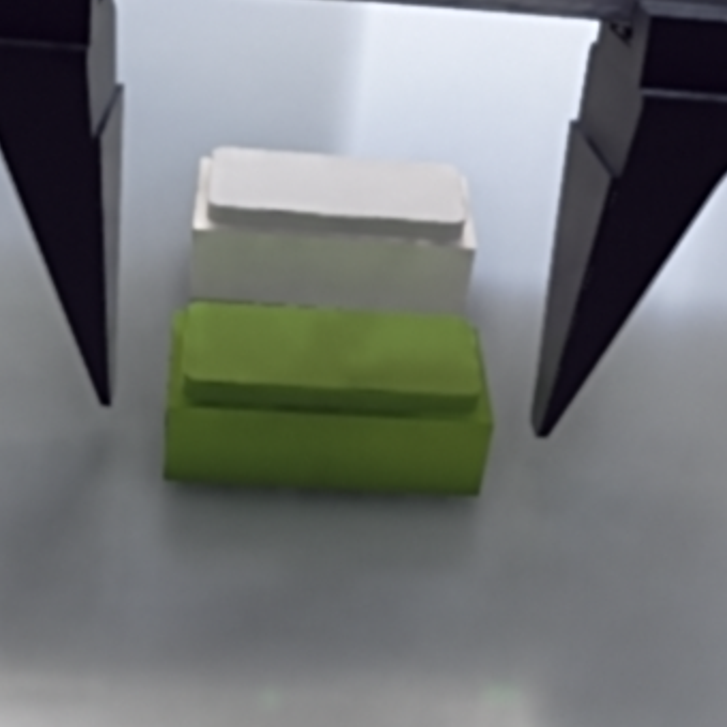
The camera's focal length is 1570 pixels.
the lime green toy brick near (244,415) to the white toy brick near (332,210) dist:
0.07 m
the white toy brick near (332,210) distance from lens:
0.35 m
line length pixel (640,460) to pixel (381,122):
0.15 m
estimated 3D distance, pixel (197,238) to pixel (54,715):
0.12 m
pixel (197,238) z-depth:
0.35 m
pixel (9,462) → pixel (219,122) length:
0.15 m
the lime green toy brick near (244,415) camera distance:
0.30 m
